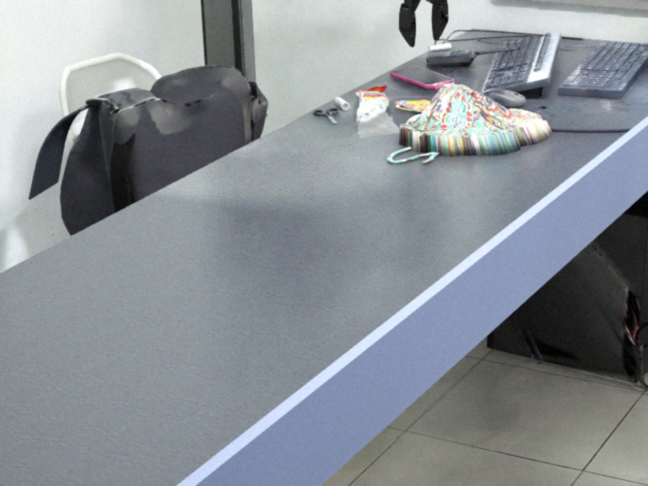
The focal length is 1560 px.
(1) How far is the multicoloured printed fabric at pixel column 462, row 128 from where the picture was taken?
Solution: Around 3.12 m.
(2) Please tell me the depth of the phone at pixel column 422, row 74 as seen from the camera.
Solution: Around 3.65 m.
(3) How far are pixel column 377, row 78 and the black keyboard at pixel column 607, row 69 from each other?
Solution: Around 0.53 m.
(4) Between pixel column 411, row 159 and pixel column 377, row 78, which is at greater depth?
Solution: Pixel column 377, row 78.
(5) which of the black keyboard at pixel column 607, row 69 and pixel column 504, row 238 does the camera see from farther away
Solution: The black keyboard at pixel column 607, row 69.
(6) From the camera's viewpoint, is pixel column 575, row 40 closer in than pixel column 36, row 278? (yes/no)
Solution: No.
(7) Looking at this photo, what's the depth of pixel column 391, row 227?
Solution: Around 2.72 m.
